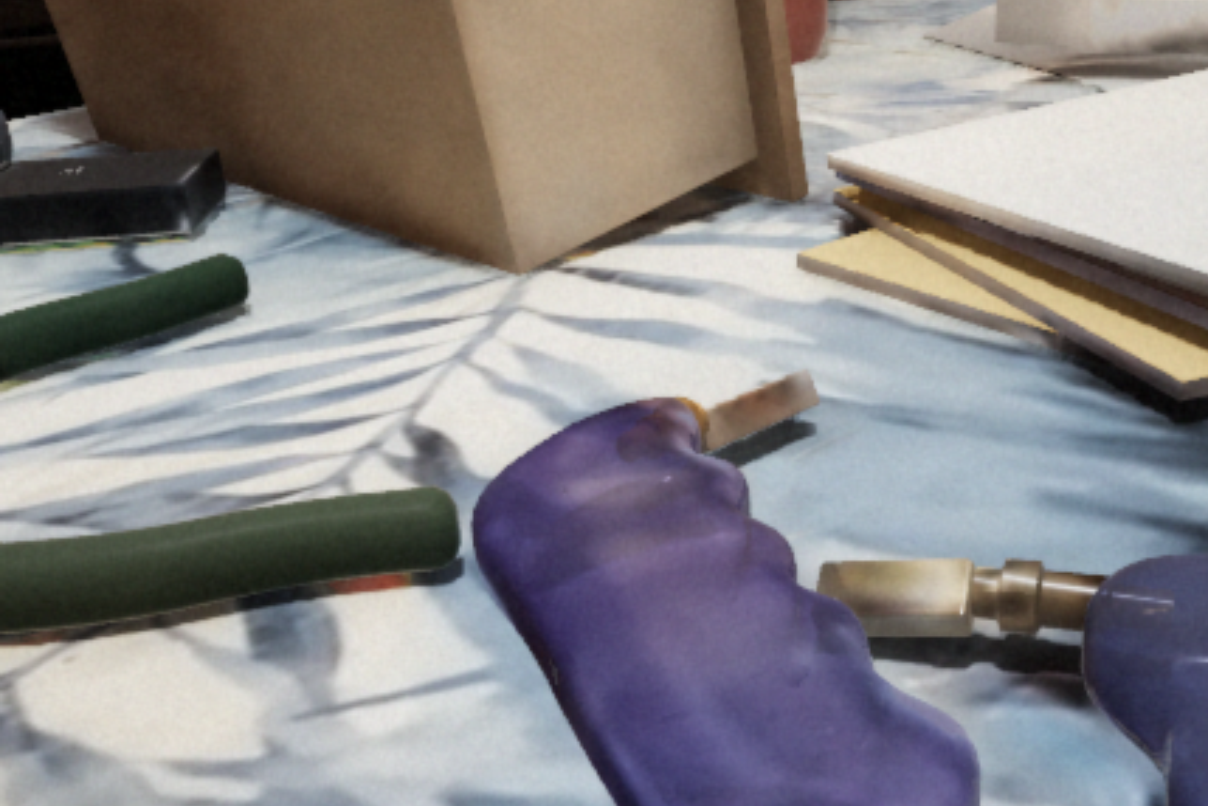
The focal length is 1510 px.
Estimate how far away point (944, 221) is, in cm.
34.9
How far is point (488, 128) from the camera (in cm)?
35.4
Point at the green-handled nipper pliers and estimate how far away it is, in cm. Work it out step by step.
Pixel: (221, 542)
Edges: (221, 513), (233, 597)
Size in the image = sqrt((233 - 221)^2 + (597 - 513)^2) = 85 px
Actual size ≈ 1.3 cm
Depth = focal length * actual size / size in the image = 1510 * 1.3 / 85 = 23.1 cm
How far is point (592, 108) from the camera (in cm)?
37.3
